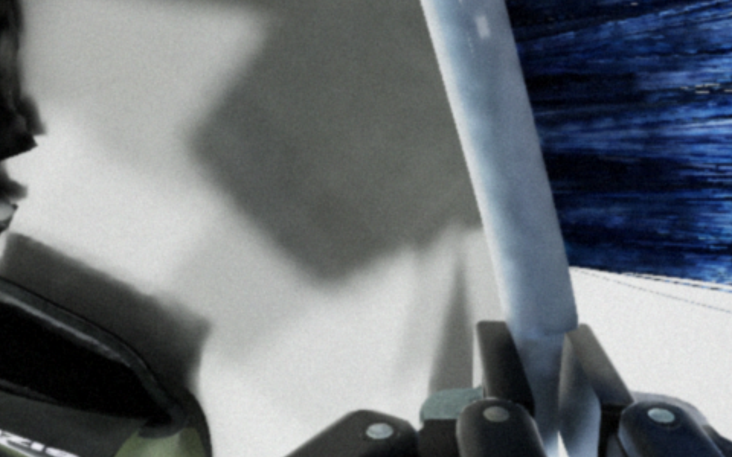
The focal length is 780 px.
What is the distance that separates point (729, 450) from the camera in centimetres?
12.2

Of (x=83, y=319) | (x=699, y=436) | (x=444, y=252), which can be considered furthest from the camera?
(x=444, y=252)

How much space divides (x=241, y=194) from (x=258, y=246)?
18 millimetres

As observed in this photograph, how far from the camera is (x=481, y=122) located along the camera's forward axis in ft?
0.414

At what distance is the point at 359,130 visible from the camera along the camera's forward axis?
0.247m

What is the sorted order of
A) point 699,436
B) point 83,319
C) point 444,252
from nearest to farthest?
point 699,436, point 83,319, point 444,252

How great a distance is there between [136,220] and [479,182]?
157mm

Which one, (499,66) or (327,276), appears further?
(327,276)

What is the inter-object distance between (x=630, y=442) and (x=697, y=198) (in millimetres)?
46

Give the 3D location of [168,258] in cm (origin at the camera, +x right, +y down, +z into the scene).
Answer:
(-6.6, 1.0, 26.2)

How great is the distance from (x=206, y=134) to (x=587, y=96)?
0.147 m

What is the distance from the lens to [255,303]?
0.870 ft

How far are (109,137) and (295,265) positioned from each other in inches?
2.86

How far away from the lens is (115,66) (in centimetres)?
24.5

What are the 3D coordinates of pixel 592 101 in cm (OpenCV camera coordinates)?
(3.9, -2.2, 13.3)

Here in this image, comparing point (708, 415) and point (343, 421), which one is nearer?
point (343, 421)

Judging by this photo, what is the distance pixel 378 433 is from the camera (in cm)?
11.5

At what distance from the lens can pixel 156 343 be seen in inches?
10.67

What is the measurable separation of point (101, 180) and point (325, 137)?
75 millimetres

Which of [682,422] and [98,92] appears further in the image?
[98,92]

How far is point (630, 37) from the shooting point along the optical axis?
0.120m

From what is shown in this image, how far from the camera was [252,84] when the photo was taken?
24.5cm

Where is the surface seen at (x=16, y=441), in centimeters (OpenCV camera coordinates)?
(-9.7, 5.9, 22.0)
